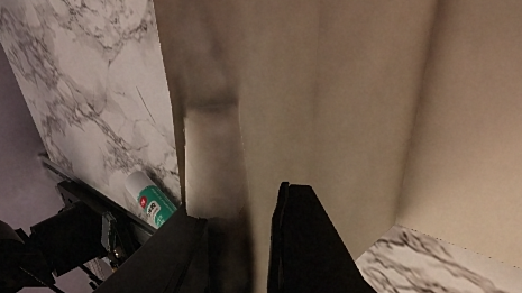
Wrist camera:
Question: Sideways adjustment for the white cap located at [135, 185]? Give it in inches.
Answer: Something like 3.5 inches to the left.

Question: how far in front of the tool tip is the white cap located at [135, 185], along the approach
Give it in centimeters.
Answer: 30.5 centimeters.

